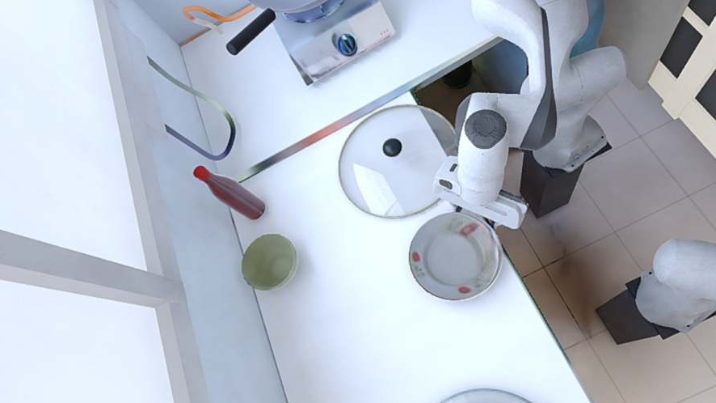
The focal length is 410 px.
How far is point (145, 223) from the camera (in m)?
0.696
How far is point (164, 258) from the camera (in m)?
0.681
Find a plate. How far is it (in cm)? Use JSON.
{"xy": [461, 243], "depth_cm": 92.4}
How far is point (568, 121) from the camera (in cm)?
110.2
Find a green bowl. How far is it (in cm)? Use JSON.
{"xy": [263, 258], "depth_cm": 102.6}
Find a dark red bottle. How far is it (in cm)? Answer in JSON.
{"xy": [225, 190], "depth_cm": 94.8}
